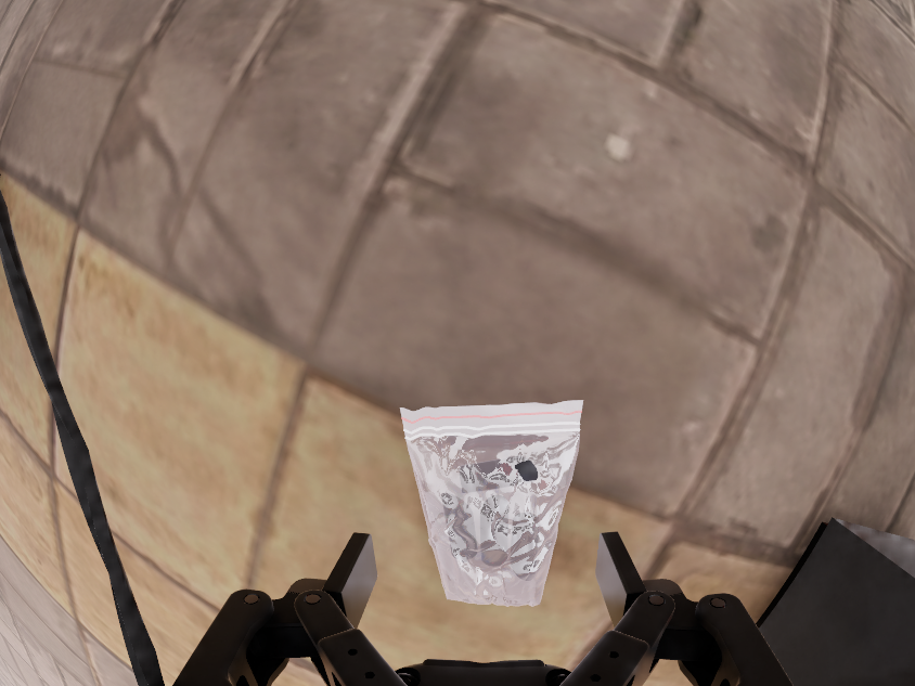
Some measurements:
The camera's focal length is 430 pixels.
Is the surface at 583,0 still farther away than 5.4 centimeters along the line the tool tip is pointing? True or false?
false
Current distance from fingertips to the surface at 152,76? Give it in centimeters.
31.8 centimeters
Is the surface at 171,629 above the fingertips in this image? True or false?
false
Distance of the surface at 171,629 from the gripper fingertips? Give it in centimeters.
28.6 centimeters
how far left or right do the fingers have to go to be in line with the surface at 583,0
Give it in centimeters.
right by 4.9 centimeters
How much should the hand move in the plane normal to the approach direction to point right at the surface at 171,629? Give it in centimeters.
left by 24.2 centimeters, then down by 14.8 centimeters
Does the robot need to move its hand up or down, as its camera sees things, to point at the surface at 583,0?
up
